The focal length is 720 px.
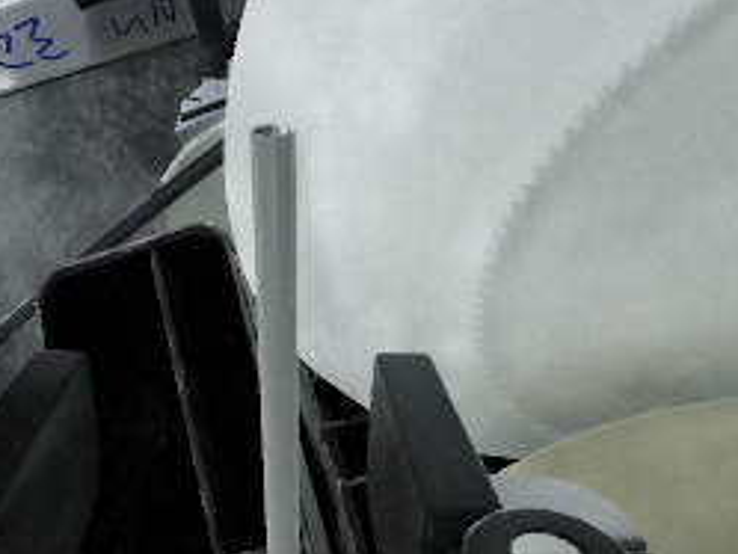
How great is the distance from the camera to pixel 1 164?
41.8 cm

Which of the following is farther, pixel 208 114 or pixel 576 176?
pixel 208 114

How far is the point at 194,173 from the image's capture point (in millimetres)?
270

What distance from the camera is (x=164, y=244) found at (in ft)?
0.67

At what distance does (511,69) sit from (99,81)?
15.49 inches

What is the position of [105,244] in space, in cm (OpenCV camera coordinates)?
(-10.9, -1.3, 28.5)

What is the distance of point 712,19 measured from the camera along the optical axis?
0.352 ft

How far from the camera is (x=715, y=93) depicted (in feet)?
0.38

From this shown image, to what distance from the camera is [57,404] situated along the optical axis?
74 mm

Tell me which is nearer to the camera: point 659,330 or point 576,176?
point 576,176

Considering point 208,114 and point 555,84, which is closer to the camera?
point 555,84

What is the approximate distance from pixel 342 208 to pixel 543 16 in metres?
0.04

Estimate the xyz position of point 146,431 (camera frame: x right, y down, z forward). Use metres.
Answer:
(-0.081, 0.056, 0.245)

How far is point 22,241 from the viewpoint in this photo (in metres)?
0.39

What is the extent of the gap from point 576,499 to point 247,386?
9.29 inches

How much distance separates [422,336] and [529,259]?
2.7 centimetres

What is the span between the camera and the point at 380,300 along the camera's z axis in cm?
14.3

